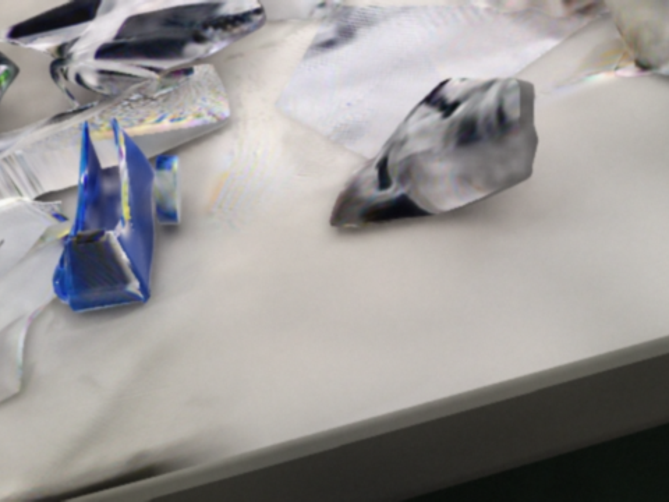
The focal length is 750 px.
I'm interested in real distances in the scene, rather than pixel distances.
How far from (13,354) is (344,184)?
385 millimetres

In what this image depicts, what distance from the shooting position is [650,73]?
965 mm

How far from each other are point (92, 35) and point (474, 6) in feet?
1.801

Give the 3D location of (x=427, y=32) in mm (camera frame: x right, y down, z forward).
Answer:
(133, -313, 1079)

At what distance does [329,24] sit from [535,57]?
0.309 metres

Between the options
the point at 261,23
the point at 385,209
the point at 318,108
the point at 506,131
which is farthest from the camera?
the point at 261,23

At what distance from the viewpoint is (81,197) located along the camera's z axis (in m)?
0.796

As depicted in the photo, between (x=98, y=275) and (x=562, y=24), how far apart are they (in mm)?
724

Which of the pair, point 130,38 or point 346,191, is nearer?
point 346,191

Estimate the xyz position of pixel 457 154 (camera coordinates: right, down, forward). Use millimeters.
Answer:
(127, -100, 772)

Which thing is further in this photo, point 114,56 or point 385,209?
point 114,56

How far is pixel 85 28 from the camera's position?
1.092 meters

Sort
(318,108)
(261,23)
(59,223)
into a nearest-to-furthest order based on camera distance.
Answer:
1. (59,223)
2. (318,108)
3. (261,23)

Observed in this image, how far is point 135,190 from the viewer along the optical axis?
0.834 metres

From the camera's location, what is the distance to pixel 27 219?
86.5 cm

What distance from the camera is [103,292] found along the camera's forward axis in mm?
760

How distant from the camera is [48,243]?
0.850 m

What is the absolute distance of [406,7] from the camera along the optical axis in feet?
3.717

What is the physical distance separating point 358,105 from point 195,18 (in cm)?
24.3

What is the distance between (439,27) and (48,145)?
0.565 metres

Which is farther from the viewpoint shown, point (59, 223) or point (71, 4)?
point (71, 4)

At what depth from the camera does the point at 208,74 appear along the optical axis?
1.020m

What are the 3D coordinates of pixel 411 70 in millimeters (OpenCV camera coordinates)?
(105, -244, 1017)
